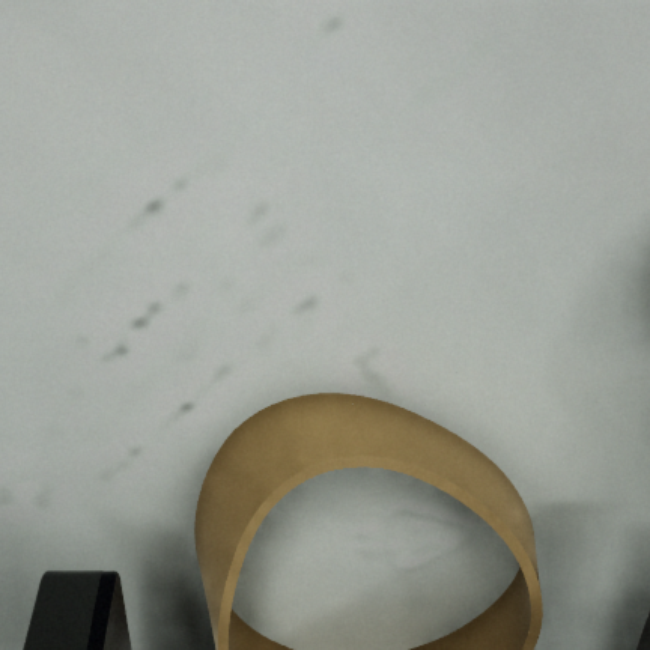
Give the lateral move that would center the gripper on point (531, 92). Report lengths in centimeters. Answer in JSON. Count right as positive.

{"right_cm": 1.1}

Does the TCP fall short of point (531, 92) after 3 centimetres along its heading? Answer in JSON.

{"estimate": false}

